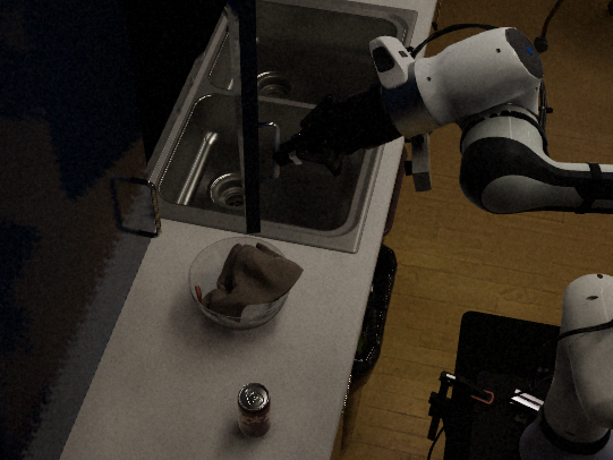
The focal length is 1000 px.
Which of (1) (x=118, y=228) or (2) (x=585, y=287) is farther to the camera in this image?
(2) (x=585, y=287)

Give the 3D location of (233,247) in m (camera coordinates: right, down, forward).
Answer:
(-0.144, 0.035, 1.986)

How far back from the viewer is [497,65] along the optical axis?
3.763 feet

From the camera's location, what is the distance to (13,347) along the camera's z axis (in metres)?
0.944

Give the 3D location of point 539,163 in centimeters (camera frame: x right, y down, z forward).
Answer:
(26.8, -7.6, 115.3)

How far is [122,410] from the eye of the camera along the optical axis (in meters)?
1.823

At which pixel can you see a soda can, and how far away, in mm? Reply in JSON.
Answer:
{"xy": [256, 395], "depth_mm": 1731}

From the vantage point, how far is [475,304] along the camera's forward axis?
3.065 metres

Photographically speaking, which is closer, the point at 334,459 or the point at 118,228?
the point at 118,228

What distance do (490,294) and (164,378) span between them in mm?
1479

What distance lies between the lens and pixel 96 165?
42.64 inches

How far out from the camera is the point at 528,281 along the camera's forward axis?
123.02 inches

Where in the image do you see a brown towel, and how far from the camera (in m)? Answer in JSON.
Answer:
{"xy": [265, 280], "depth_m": 1.888}

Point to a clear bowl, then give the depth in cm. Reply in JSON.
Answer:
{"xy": [206, 275], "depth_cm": 199.1}

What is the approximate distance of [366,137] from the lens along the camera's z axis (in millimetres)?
1238

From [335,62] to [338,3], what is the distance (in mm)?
153

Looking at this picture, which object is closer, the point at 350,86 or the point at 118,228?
the point at 118,228

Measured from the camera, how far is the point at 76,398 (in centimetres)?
115.8

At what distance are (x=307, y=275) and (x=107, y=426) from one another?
0.502 meters

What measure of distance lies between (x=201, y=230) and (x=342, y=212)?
36.5cm
